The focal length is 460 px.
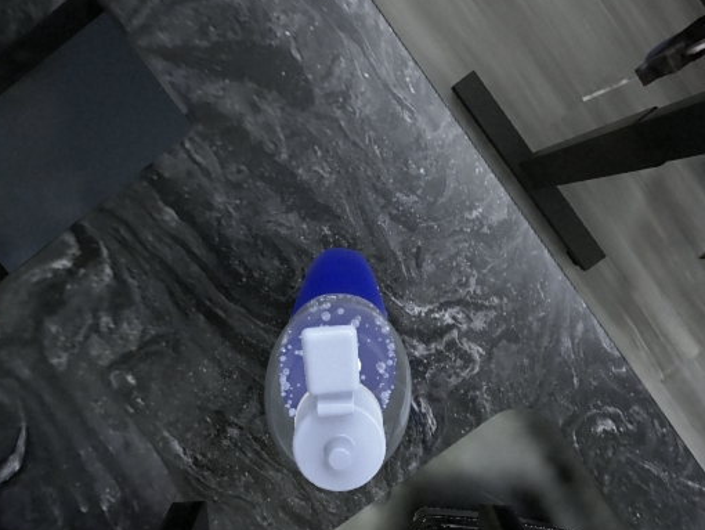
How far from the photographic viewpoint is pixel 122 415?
407 mm

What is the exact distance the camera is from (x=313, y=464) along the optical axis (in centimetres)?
14.2

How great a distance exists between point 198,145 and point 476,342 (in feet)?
0.976

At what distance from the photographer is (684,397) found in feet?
4.426

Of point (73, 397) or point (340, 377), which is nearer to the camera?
point (340, 377)

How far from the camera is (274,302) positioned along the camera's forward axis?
15.92 inches

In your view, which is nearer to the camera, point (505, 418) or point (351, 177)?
point (351, 177)

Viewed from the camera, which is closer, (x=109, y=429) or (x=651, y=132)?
(x=109, y=429)

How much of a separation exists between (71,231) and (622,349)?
1.405m

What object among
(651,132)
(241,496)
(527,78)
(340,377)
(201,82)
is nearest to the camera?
(340,377)

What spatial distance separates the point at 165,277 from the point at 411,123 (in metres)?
0.251

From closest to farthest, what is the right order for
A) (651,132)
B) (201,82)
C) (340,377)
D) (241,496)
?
(340,377), (201,82), (241,496), (651,132)

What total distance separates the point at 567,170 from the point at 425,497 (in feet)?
2.516

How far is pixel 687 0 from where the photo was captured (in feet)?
4.122

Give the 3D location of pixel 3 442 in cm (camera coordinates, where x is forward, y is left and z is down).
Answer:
(40.5, 31.5, 16.0)

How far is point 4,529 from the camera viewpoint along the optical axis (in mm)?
411

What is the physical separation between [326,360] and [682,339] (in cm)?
154.0

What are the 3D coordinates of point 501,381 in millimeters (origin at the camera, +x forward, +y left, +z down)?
(418, -134, 105)

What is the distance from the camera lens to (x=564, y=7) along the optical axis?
124.5 centimetres

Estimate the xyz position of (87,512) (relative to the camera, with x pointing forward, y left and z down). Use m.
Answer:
(0.413, 0.243, 0.227)

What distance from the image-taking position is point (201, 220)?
396mm

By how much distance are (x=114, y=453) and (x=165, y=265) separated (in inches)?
7.05

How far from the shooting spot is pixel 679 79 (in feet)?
4.176
